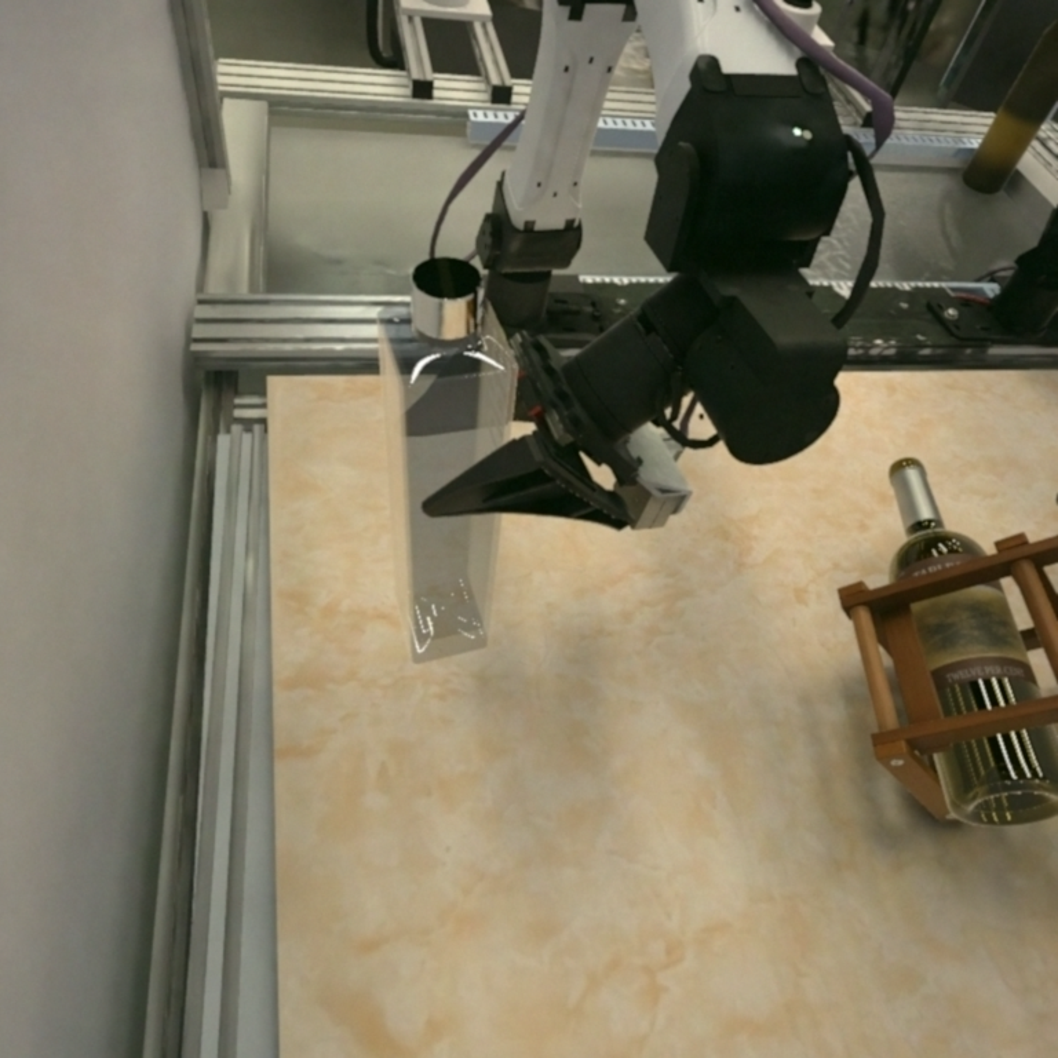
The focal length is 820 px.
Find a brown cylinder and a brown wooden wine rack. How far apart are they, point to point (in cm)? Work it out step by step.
Brown cylinder: at (1003, 138), depth ≈ 123.5 cm
Brown wooden wine rack: at (858, 602), depth ≈ 57.8 cm
Difference in the image plane ≈ 79.8 cm
Depth difference = 123.5 - 57.8 = 65.7 cm
Straight-line distance = √(difference in the image plane² + depth difference²) = √(79.8² + 65.7²) = 103.4 cm
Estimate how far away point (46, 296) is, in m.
0.45
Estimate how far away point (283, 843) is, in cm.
51.3
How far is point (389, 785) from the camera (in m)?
0.55
